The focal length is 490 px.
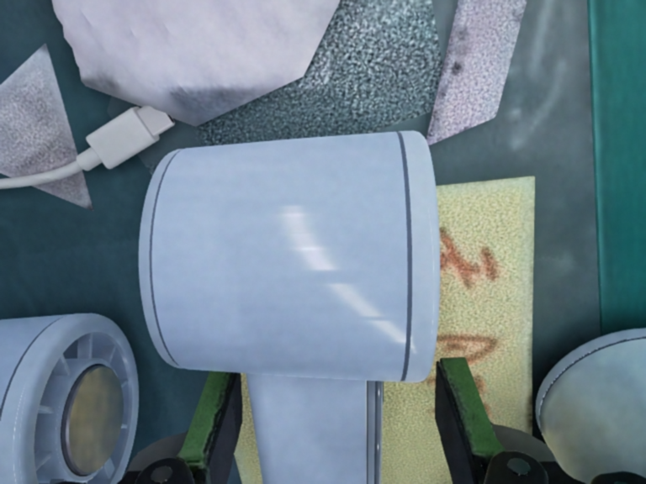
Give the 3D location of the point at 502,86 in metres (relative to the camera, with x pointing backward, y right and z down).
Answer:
(-0.131, 0.048, -0.042)

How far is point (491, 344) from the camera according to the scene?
162mm

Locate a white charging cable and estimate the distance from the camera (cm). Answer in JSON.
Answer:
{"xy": [9, 182], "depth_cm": 14.3}

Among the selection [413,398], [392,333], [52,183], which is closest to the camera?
[392,333]

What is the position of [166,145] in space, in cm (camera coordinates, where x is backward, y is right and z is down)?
(-14.1, -4.5, -2.8)

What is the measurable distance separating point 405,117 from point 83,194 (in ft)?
0.319

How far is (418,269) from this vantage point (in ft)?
0.296

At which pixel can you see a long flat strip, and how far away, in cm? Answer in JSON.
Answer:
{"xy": [469, 46], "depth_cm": 12.8}

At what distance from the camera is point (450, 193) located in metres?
0.144

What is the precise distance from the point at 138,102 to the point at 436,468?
0.159 m

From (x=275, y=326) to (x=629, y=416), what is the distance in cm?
10.1

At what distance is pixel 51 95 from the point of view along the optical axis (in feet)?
0.447

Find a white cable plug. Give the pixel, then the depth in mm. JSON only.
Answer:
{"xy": [137, 132], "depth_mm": 134}

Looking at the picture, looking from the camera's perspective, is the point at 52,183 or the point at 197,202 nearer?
the point at 197,202

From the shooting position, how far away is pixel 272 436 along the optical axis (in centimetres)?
13.2

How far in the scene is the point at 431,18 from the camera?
12.7 centimetres

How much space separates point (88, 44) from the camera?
0.122 meters

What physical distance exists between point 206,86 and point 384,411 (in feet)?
0.398

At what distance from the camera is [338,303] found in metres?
0.093

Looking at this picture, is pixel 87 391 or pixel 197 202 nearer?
pixel 197 202
